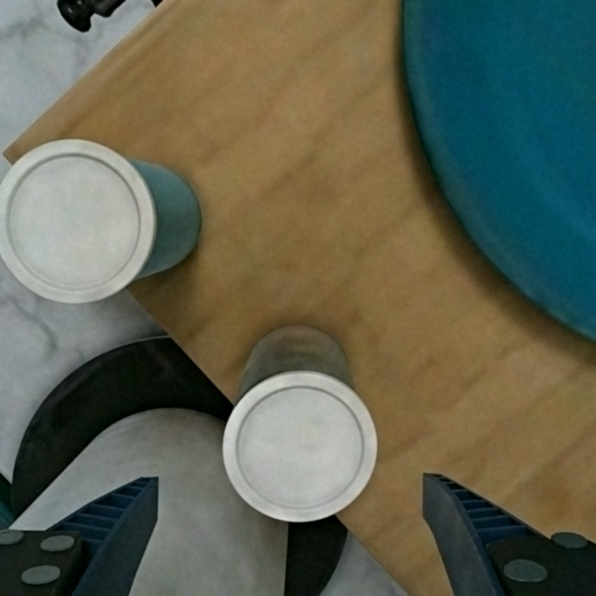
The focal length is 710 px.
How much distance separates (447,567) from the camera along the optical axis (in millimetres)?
137

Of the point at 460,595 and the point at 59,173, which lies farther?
the point at 59,173

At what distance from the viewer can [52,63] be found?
395 mm

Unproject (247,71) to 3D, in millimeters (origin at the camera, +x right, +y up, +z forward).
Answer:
(-19, 84, 262)

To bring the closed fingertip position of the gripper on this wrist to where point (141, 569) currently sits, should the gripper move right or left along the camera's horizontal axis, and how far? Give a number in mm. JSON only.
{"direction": "left", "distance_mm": 50}

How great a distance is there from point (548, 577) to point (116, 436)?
29.2cm

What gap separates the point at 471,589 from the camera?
116 millimetres

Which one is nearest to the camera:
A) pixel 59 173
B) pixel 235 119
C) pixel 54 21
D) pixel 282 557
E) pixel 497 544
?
pixel 497 544

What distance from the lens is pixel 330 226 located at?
270mm

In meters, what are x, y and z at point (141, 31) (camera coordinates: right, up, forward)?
(-0.058, 0.098, 0.260)

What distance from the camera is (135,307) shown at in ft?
1.356

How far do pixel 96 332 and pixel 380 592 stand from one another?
23.6 cm

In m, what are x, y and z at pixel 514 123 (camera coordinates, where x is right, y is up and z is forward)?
(0.080, 0.064, 0.261)

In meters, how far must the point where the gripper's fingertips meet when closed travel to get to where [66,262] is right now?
0.083

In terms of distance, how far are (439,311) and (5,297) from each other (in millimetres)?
265

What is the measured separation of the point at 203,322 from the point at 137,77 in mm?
95

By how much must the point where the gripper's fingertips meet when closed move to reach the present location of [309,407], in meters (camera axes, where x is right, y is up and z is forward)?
(0.005, 0.014, 0.027)

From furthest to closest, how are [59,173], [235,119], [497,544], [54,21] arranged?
[54,21], [235,119], [59,173], [497,544]

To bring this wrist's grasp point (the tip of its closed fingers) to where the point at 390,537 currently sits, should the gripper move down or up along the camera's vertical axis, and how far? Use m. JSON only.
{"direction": "down", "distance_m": 0.053}

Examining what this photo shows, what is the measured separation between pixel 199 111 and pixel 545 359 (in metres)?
0.164

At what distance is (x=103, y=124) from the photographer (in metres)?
0.265

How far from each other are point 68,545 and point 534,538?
7.4 centimetres

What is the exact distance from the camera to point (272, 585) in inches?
11.93

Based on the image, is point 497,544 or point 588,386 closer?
point 497,544

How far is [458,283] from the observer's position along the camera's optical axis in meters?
0.273

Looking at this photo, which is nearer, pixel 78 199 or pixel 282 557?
pixel 78 199

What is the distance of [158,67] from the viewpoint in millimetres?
262
